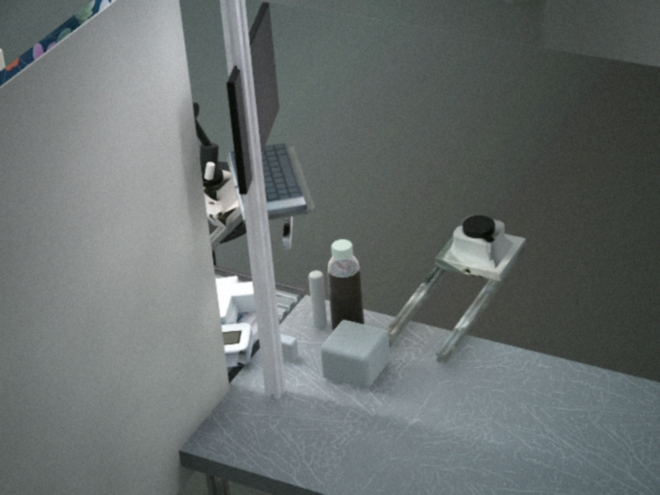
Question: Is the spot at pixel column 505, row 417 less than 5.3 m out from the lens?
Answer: yes

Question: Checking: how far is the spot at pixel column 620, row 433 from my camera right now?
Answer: approx. 2.97 m

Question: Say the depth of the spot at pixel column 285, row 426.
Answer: approx. 3.05 m

